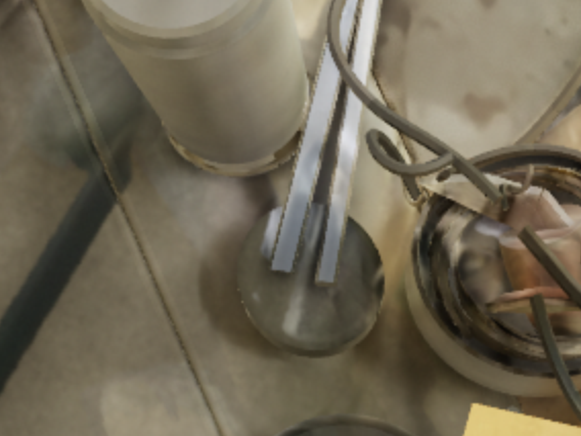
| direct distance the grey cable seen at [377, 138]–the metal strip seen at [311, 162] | 0.10 m |
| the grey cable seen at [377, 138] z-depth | 1.47 m |
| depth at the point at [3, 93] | 1.62 m |
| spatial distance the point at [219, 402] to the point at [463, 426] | 0.16 m |
